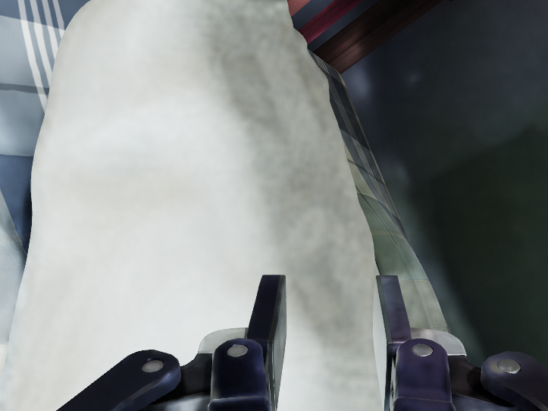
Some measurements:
Euclidean distance to the spot at (166, 191) from fingertips	262 mm
